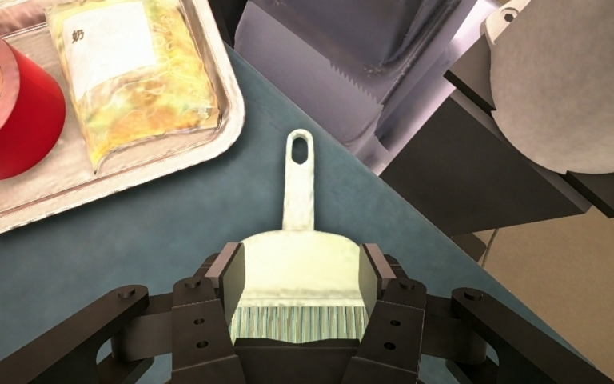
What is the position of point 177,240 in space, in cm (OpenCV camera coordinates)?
(-9.7, 3.6, 25.5)

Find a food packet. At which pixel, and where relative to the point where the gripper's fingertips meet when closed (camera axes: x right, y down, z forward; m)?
(156,75), offset (-0.106, -0.117, 0.093)

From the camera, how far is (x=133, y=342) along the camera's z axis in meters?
0.100

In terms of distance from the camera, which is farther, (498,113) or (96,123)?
(498,113)

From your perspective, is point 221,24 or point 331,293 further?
point 221,24

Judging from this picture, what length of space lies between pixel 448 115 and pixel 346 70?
0.647 feet

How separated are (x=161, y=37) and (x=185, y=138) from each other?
74 mm

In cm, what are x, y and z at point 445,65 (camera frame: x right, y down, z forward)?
(27.5, -25.1, 67.2)

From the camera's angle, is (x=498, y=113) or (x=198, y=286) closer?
(x=198, y=286)

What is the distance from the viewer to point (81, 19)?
0.250 m

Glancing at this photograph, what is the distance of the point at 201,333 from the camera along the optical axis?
7.6cm

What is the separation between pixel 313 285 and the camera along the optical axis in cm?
23.5

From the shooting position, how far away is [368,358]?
0.068 metres

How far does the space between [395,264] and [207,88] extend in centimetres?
19.6

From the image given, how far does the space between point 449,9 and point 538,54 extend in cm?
19.3

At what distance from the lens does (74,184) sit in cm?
26.1

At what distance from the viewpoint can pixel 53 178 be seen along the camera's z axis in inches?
10.33

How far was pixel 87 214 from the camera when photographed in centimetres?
25.9
